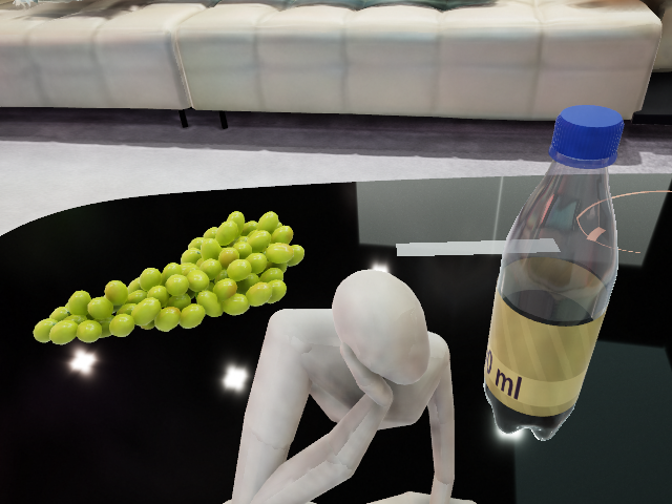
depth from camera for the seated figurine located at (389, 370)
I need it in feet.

0.6 feet, roughly.

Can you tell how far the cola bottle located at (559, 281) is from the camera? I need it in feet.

The depth is 0.9 feet.

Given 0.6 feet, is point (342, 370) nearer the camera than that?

No.

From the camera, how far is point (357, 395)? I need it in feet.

Approximately 0.8 feet.

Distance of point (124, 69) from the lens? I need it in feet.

I'd say 5.7 feet.

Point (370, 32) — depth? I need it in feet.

About 4.9 feet from the camera.

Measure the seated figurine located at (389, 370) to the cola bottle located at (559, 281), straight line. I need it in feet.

I get 0.4 feet.

